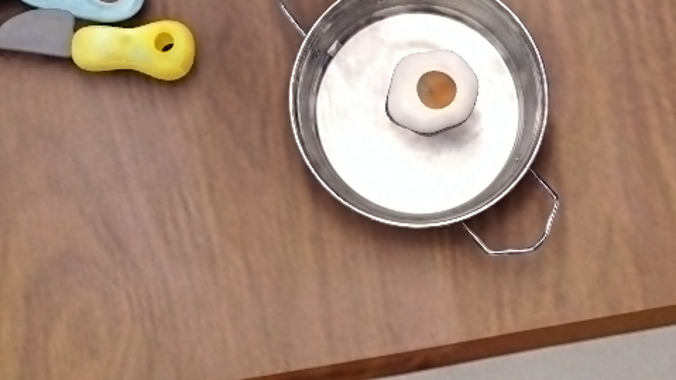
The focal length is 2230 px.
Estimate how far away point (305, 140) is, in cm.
86.8
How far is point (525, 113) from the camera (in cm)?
90.0
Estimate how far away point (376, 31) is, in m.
0.905
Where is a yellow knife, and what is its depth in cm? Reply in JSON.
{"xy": [100, 47], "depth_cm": 88.0}
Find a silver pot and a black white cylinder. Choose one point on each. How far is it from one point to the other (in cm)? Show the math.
Silver pot: pixel (330, 92), depth: about 89.8 cm
Black white cylinder: pixel (424, 86), depth: about 86.5 cm
Gap in the image plane: about 3.9 cm
Depth gap = 89.8 - 86.5 = 3.3 cm
Straight-line distance = sqrt(gap in the image plane^2 + depth gap^2) = sqrt(3.9^2 + 3.3^2) = 5.1 cm
